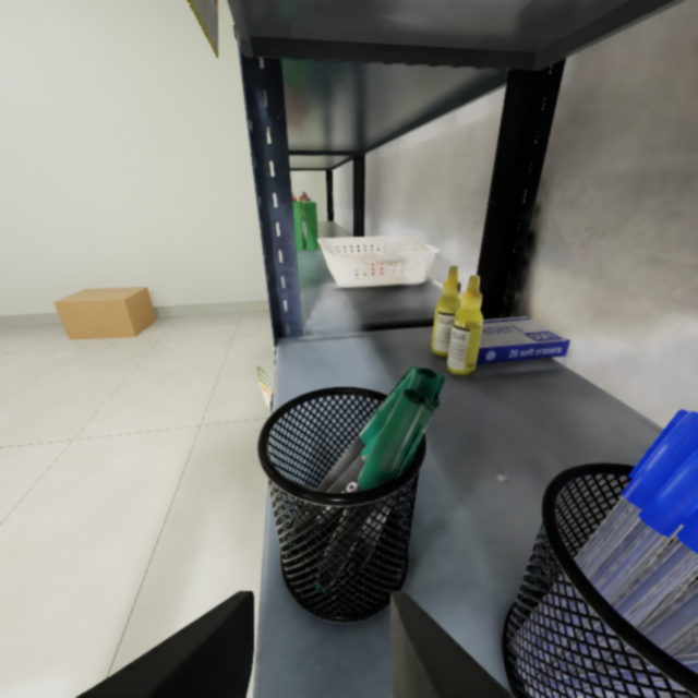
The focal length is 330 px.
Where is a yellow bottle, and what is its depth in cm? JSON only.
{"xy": [460, 333], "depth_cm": 38.8}
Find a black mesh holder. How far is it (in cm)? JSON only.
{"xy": [551, 529], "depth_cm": 12.0}
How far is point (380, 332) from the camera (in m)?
0.545
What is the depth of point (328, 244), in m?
0.972
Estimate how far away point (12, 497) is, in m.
1.317
